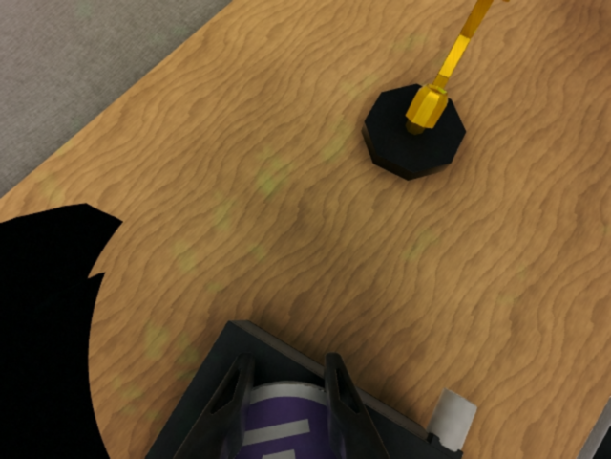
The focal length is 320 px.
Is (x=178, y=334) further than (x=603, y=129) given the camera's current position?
No

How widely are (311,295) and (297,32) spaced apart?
14.8 centimetres

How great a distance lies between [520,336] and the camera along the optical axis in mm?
142

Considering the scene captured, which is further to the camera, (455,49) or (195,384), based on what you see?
(455,49)

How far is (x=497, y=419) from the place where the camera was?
13.3cm

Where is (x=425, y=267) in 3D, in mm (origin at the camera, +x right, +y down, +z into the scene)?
(55, 17, 150)

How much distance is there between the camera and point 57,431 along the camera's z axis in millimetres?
13

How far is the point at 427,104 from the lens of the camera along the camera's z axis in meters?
0.121

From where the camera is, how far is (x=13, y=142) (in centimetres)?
18.5

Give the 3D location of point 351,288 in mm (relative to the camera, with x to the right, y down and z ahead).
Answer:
(21, 27, 147)

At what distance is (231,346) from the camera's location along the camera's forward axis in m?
0.105

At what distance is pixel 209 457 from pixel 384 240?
11.0 cm

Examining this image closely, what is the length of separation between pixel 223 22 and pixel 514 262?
0.200 meters

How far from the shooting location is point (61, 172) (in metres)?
0.162

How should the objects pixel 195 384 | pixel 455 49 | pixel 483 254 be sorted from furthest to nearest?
pixel 483 254 → pixel 455 49 → pixel 195 384

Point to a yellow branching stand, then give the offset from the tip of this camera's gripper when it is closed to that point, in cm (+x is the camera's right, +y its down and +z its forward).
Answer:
(419, 146), offset (5.9, -7.8, 5.1)

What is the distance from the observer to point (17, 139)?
185 mm

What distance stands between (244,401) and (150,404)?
72 millimetres
